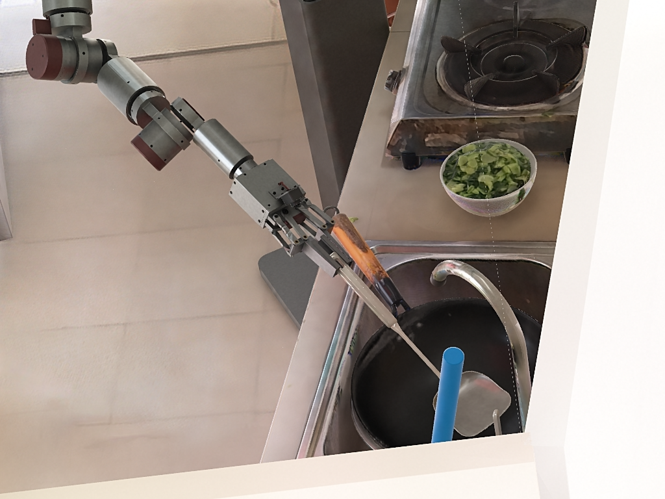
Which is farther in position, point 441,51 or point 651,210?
point 441,51

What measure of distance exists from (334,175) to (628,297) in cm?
150.7

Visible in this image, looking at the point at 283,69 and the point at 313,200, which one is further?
the point at 283,69

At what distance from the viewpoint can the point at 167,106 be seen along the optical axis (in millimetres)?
3198

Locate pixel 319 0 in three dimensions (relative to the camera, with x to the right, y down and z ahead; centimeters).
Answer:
(-2.4, -45.0, 361.8)

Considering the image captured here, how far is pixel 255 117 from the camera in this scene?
4711 mm

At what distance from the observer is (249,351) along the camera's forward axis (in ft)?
13.44

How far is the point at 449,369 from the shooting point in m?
2.26

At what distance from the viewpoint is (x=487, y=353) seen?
10.321 feet

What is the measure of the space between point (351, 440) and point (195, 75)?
1978 mm

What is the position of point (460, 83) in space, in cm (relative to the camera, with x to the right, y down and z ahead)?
(21.4, -27.7, 334.5)

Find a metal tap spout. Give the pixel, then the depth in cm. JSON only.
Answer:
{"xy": [439, 279], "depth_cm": 271.8}

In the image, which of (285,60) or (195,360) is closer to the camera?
(195,360)

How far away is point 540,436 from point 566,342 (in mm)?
130

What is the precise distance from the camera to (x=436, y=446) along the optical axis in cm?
191.7

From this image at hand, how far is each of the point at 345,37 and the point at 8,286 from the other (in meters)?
1.11

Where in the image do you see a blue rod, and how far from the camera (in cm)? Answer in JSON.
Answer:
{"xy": [448, 395], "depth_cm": 230.6}

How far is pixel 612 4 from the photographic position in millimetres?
2425

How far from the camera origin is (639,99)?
2556 millimetres

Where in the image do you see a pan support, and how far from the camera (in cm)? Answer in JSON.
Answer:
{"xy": [566, 51], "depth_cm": 336.0}
